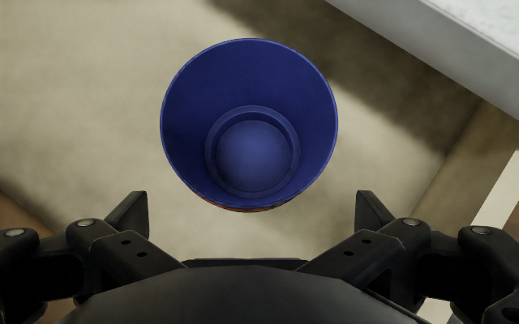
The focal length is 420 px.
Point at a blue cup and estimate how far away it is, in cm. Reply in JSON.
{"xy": [231, 95], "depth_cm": 23.1}
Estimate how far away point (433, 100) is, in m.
0.30
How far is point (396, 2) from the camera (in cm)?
14.7
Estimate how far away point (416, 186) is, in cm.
28.6
